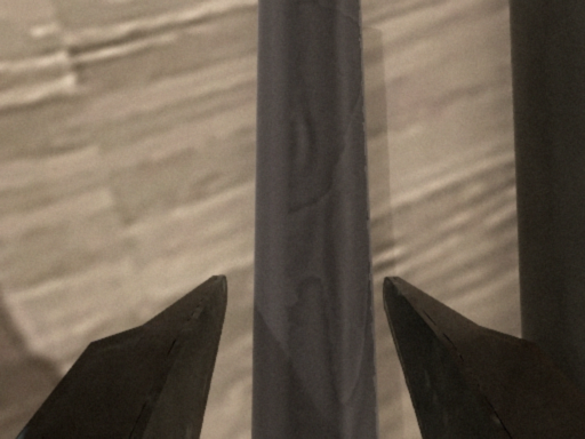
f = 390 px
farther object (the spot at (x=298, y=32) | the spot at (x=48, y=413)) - The spot at (x=298, y=32).
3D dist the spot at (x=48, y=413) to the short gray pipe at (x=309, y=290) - 1.8 inches.
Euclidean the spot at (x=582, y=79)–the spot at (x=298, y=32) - 2.5 inches.
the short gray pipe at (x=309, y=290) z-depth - 3.0 inches.
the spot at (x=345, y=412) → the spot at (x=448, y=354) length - 1.2 inches.
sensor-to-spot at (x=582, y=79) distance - 3.4 inches.
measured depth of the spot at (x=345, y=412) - 2.9 inches.
